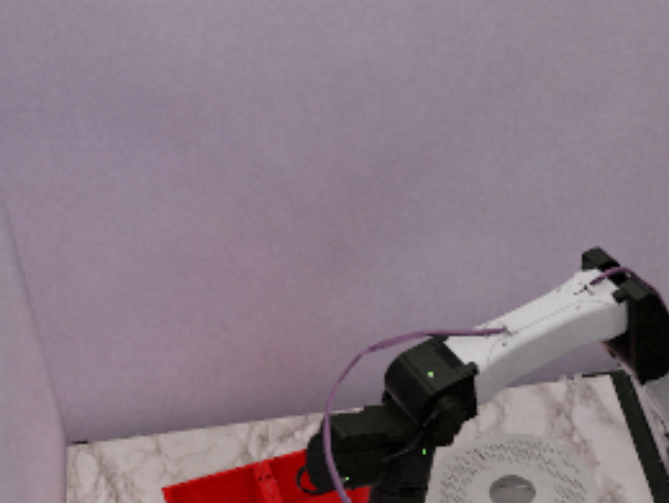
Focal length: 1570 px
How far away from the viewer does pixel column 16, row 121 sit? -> 178 cm
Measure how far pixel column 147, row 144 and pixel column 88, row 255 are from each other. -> 17 cm
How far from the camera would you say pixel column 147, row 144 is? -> 182 cm
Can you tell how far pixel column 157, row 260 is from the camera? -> 192 cm
